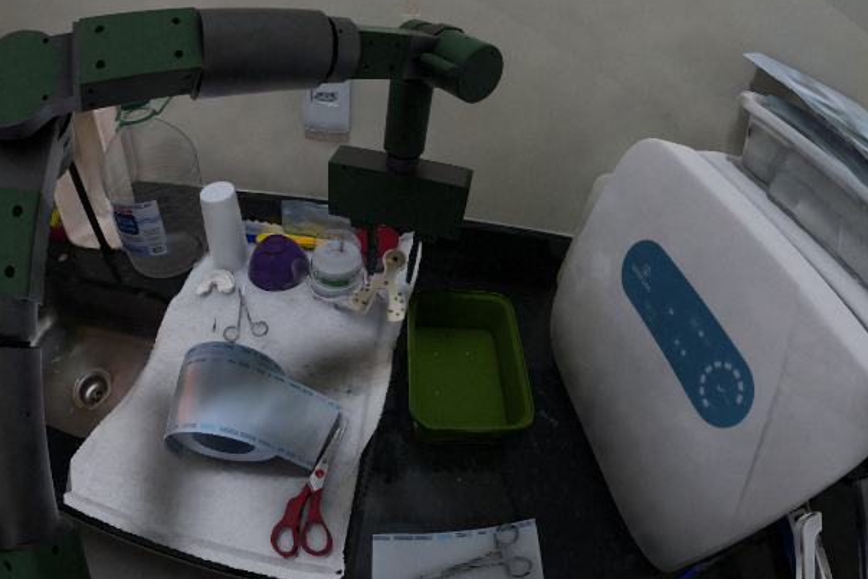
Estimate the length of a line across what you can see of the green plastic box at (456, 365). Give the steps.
Physical size ≈ 15.3 cm
Edges: (408, 365), (525, 365)
Size in pixels = 525 − 408 = 117 px
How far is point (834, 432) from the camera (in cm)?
21.9
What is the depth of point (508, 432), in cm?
52.4
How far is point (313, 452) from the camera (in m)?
0.485
